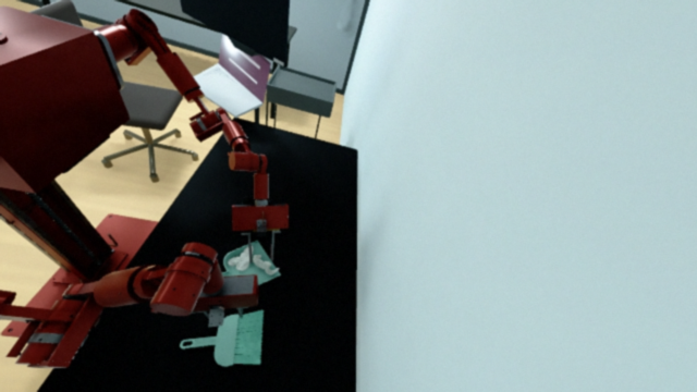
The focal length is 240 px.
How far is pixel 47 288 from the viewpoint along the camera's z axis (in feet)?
3.273

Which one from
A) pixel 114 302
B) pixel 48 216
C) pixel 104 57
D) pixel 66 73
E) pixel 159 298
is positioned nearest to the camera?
pixel 159 298

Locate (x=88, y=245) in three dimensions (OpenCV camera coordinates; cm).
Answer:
(-107.8, 20.6, 101.5)

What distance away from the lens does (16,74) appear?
1.414ft

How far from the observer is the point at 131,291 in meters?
0.385

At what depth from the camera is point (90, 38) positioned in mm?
547

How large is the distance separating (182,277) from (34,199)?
2.719ft

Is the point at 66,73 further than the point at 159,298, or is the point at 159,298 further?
the point at 66,73

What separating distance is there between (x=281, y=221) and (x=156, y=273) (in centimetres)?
40.7

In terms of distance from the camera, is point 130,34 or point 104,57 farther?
point 130,34

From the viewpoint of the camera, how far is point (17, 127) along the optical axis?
449 millimetres

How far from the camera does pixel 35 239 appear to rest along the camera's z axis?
79.2 centimetres

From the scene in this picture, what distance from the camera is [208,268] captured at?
385 millimetres

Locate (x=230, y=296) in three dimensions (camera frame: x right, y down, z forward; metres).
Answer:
(-0.239, 0.204, 0.494)

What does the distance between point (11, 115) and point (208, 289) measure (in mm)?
465

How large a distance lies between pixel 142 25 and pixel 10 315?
77.1cm

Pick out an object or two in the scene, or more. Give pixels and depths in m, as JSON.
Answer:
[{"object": "green hand brush", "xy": [223, 345], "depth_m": 0.645}, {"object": "white crumpled tissue", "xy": [242, 261], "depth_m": 0.801}]

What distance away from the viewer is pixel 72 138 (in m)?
0.554
